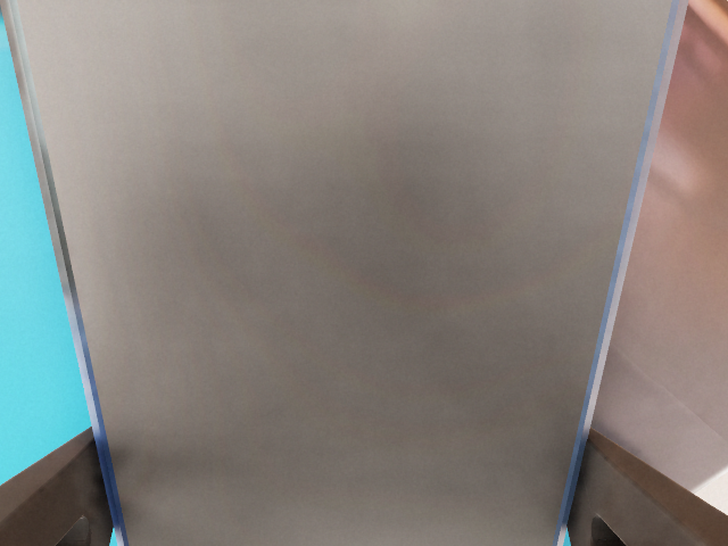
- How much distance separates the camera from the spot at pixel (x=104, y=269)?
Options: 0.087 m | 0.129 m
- 0.087 m
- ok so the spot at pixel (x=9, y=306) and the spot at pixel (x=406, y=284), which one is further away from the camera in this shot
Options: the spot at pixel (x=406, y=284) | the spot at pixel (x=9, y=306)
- the spot at pixel (x=9, y=306)
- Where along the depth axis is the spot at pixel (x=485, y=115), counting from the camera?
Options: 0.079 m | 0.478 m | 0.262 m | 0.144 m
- 0.079 m
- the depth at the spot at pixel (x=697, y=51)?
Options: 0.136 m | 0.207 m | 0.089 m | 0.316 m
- 0.136 m
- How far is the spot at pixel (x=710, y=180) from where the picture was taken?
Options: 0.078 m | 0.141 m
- 0.141 m
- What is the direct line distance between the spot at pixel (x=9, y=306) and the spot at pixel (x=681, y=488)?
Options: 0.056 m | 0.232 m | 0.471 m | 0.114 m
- 0.114 m
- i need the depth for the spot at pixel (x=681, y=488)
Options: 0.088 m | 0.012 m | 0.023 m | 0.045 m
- 0.088 m
